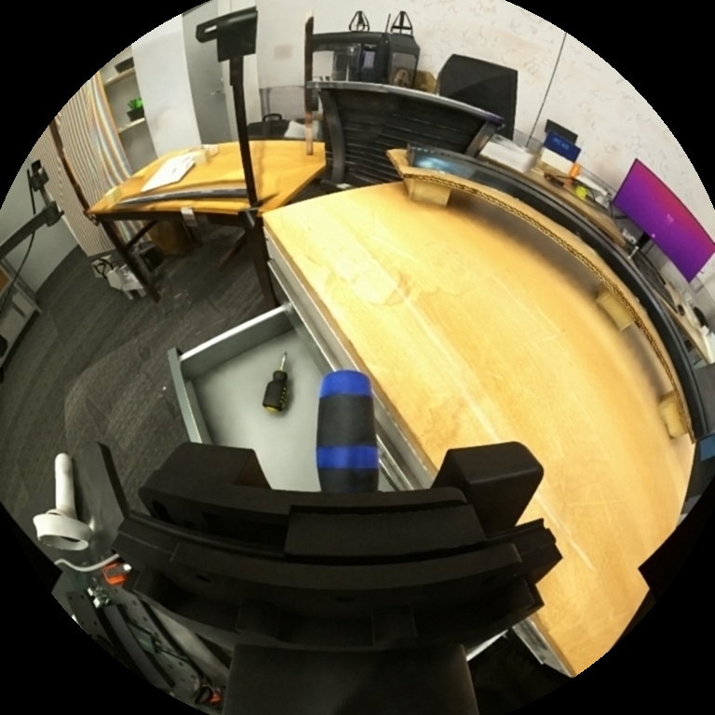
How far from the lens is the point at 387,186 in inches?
13.92

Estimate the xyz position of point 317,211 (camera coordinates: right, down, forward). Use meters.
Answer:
(-0.051, -0.187, 0.304)

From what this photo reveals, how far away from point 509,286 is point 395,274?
0.139 meters

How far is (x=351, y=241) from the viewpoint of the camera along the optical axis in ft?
0.908

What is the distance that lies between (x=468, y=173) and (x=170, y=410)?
4.420 ft

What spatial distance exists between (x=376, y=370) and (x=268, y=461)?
0.819 ft

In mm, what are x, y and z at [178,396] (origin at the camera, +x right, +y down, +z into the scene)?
(-251, 54, 312)

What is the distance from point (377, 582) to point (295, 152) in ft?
3.653

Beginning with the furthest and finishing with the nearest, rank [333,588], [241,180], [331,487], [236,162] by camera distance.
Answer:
[236,162]
[241,180]
[331,487]
[333,588]

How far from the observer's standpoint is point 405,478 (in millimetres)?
219

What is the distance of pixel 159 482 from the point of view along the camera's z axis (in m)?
0.034

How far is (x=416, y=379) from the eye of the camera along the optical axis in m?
0.203

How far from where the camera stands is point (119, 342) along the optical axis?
1151 millimetres

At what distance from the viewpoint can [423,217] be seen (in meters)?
0.315

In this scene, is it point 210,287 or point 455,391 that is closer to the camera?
point 455,391

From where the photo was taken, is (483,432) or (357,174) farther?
(357,174)

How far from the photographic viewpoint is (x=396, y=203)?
12.90 inches

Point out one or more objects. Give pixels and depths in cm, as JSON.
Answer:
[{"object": "blue screwdriver", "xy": [341, 415], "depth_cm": 13.8}, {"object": "curved black strip", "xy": [575, 234], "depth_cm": 26.2}, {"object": "drawer", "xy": [303, 321], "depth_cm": 29.1}]
